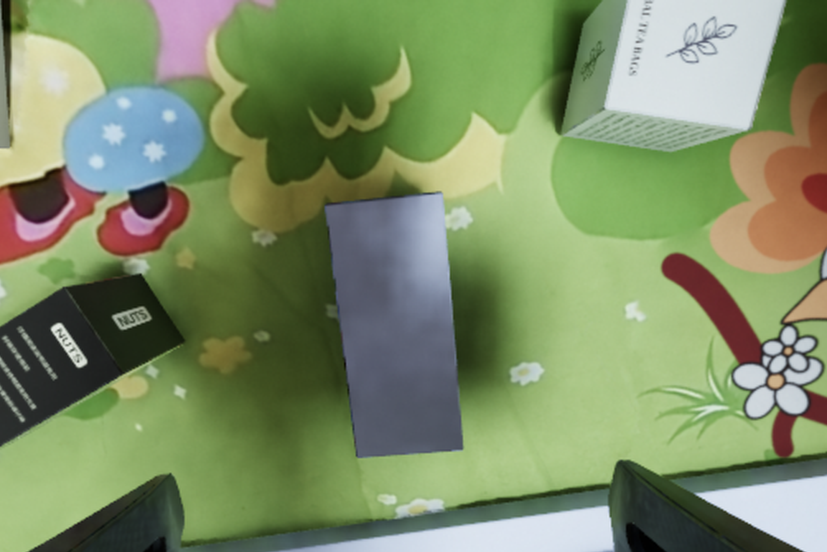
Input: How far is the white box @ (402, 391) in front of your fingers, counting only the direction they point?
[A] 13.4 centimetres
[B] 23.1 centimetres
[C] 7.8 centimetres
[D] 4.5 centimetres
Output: D
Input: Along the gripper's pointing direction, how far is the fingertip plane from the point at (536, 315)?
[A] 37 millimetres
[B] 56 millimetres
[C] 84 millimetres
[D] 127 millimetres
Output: C
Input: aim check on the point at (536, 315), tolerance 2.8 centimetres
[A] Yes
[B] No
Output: B
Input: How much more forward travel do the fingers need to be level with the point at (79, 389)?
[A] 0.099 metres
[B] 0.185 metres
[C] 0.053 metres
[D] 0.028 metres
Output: C
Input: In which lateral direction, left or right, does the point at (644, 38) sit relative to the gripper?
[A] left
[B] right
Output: B
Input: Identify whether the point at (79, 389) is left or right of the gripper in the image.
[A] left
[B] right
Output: A
